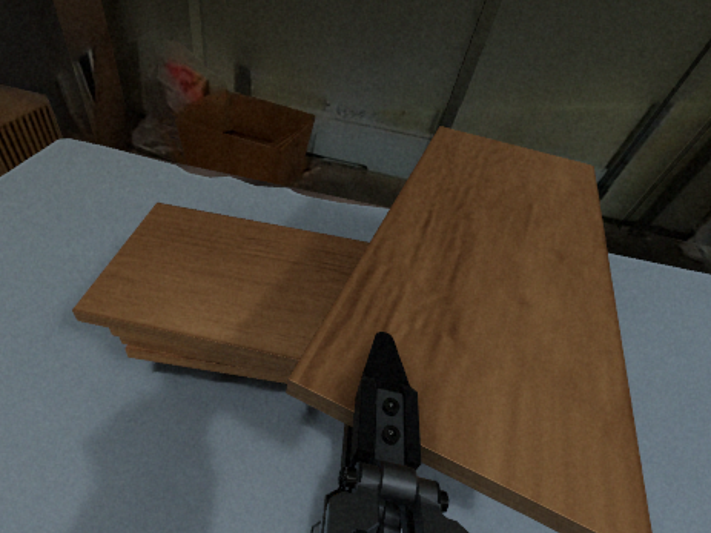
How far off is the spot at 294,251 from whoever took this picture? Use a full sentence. Seen from the camera, the spot at 294,251 lies at a depth of 30.0 cm.
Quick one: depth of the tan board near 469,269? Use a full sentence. In camera coordinates, the tan board near 469,269 has a depth of 22.2 cm.
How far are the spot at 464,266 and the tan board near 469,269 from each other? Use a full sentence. Going straight from the spot at 464,266 to the tan board near 469,269 covers 0.3 cm.
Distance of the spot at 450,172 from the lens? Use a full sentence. As far as I can tell, the spot at 450,172 is 30.5 cm from the camera.
